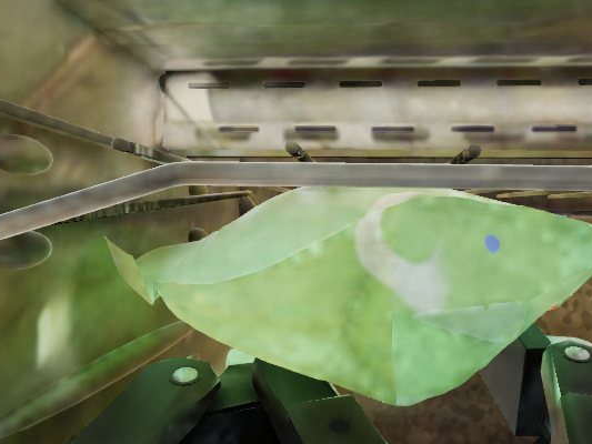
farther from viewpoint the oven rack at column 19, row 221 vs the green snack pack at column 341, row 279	the green snack pack
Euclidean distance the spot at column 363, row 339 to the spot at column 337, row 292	9mm
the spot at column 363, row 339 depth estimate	108mm
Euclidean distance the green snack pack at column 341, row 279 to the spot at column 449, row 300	19mm
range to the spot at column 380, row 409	269mm
